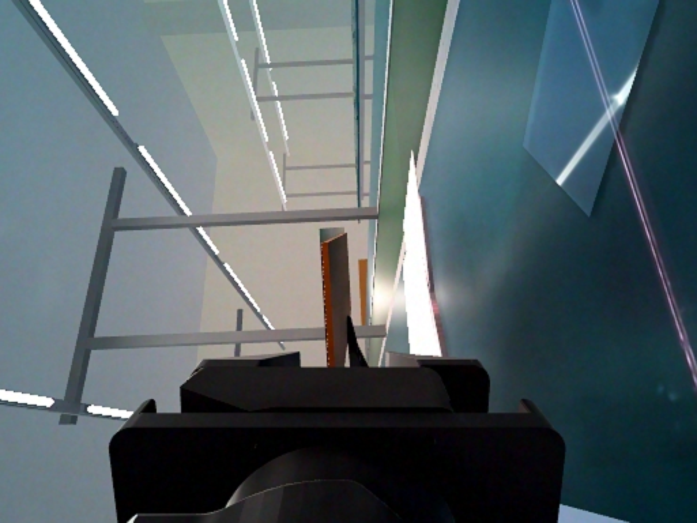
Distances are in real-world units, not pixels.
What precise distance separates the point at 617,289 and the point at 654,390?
0.043 m

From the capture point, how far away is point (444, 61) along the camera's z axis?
0.509 m

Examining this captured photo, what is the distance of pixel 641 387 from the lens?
18.0 centimetres

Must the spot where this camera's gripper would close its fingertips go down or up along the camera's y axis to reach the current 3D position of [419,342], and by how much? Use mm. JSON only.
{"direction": "down", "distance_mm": 86}

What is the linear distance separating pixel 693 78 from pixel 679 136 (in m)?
0.018

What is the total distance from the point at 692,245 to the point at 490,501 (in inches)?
4.39

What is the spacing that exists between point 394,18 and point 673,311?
3.410 feet

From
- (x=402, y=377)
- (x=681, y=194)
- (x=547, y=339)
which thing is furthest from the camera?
(x=547, y=339)

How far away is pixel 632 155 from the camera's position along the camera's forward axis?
18.0 centimetres

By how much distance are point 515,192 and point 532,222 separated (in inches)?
1.42

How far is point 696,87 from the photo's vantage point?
14.5 centimetres

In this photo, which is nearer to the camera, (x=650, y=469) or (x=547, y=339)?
(x=650, y=469)

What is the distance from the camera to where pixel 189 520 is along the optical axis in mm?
79

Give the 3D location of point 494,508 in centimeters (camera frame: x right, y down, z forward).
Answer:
(3.4, 5.7, 10.4)

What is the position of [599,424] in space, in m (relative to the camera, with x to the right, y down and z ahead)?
(0.118, 0.077, 0.213)

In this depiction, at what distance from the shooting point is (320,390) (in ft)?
0.390

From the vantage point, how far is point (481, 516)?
0.104 metres

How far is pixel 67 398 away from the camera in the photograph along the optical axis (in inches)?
63.87

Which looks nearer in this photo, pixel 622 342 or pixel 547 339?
pixel 622 342

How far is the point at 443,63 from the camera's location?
1.693 feet

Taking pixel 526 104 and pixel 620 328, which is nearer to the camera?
pixel 620 328

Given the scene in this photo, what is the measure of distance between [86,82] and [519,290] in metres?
1.920

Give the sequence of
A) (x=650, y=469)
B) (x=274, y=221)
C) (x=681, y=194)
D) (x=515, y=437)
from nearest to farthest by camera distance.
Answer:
(x=515, y=437) → (x=681, y=194) → (x=650, y=469) → (x=274, y=221)

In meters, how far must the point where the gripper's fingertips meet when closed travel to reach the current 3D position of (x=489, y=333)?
0.216

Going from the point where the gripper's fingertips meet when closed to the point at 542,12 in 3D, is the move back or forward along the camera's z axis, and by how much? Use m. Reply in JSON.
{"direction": "forward", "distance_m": 0.049}

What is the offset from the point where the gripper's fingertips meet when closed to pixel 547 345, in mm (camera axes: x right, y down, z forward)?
(120, 2, 61)

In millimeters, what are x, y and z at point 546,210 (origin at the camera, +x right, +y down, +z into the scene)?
(114, -29, 261)
